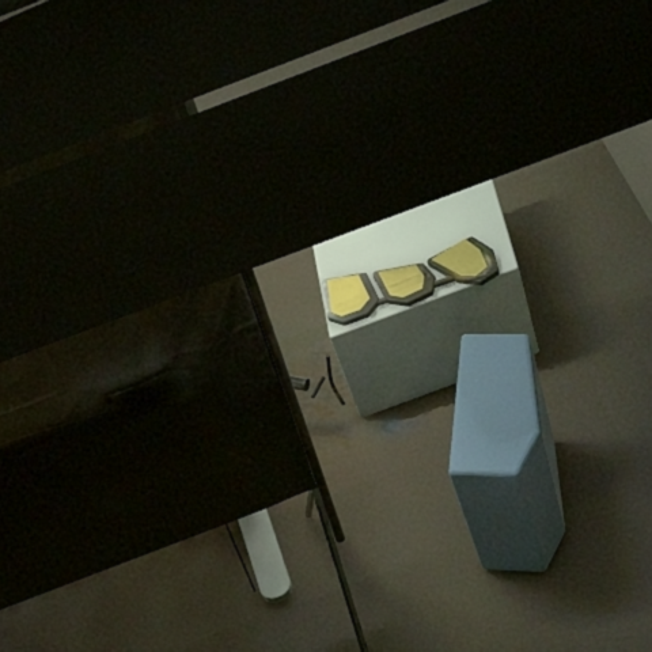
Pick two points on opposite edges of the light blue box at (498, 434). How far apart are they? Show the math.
True size: about 52.1 cm
Endpoints: (486, 334), (515, 570)
Size in pixels = sqrt((515 - 486)^2 + (570 - 334)^2) = 238 px
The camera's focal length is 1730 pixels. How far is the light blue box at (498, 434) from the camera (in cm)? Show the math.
Distance = focal length * true size / size in pixels = 1730 * 52.1 / 238 = 378.7 cm
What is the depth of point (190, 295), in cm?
314.7
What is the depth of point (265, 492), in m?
3.607
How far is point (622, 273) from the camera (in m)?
4.228
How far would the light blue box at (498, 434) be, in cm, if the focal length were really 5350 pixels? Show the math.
Distance = focal length * true size / size in pixels = 5350 * 52.1 / 238 = 1171.2 cm
